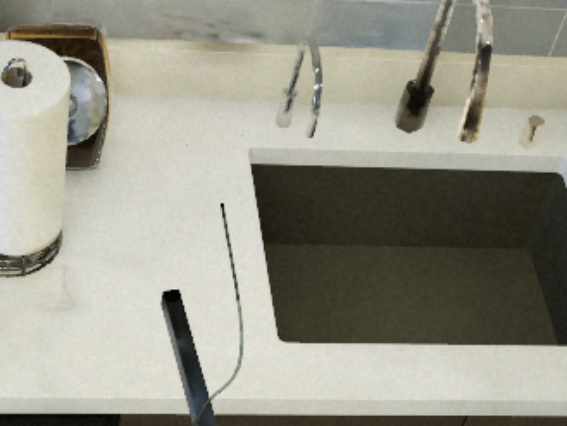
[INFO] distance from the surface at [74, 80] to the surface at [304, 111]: 0.4 metres
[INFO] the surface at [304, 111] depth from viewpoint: 2.6 metres
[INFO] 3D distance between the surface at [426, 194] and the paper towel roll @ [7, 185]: 0.8 metres
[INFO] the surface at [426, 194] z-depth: 2.7 metres
